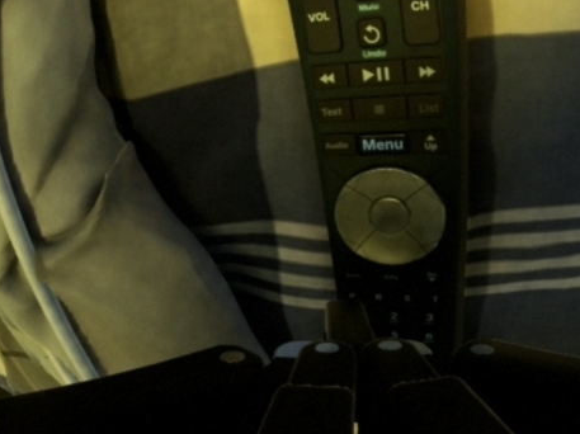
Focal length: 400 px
(1) In the image from the wrist camera, what shift lines the gripper up on the surface at x=449, y=291?
(A) left by 3.6 centimeters; up by 1.1 centimeters
(B) right by 3.6 centimeters; up by 1.1 centimeters
Solution: B
(2) find the forward offset of the surface at x=206, y=69 from the fingertips along the gripper's pointing direction
(A) 17.1 centimeters
(B) 1.8 centimeters
(C) 3.8 centimeters
(D) 8.1 centimeters
Solution: B
(3) Which direction and how far sideways to align the fingertips with the surface at x=206, y=69?
(A) right by 4.9 centimeters
(B) left by 4.9 centimeters
Solution: B
(4) Determine the left-right offset of the surface at x=576, y=288 from the fingertips.
(A) left by 9.5 centimeters
(B) right by 9.5 centimeters
Solution: B
(5) How far should the end effector advance along its axis to be level with the surface at x=449, y=291?
Solution: 0.5 centimeters
(6) Seen from my wrist camera, is the surface at x=576, y=288 above or below my line, and how far?
Solution: Up by 0.4 centimeters
